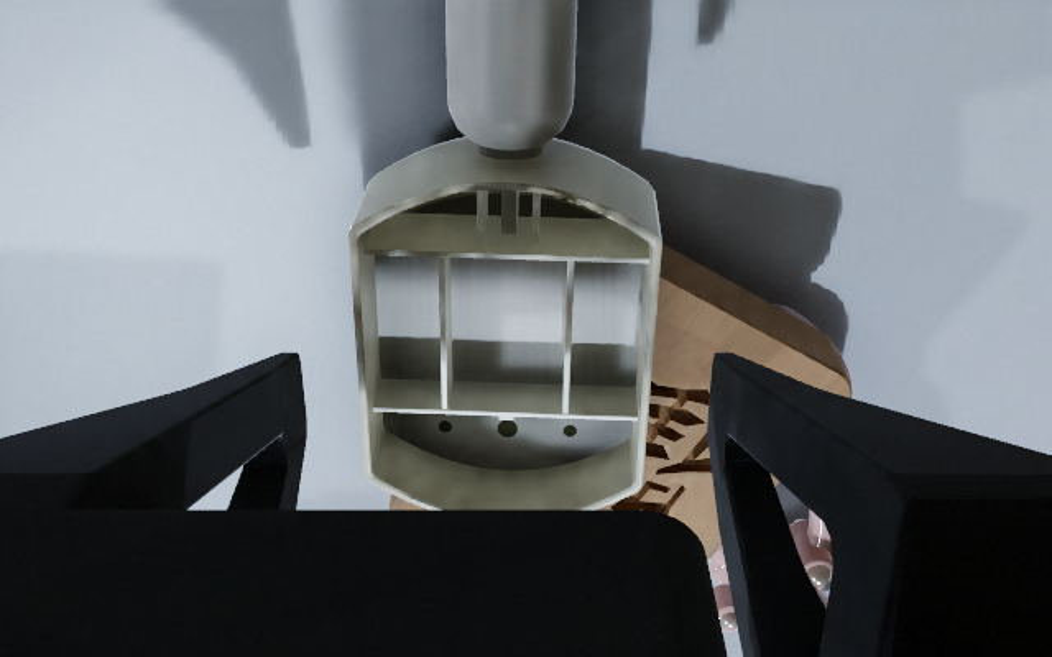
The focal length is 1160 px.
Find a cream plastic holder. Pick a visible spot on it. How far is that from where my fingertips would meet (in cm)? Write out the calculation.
Where the fingertips would meet: pixel (506, 390), depth ≈ 17.5 cm
Cream plastic holder: pixel (513, 242), depth ≈ 17.9 cm
Forward = object depth − fingertip depth = 17.9 − 17.5 = 0.4 cm
Right of the fingertips ≈ 0.1 cm
Down from the fingertips ≈ -2.3 cm
Straight-line distance = √(forward² + right² + down²) = √(0.4² + 0.1² + (-2.3)²) = 2.3 cm
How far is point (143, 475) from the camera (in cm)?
10.9
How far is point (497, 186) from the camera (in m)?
0.165
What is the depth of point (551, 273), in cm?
18.6
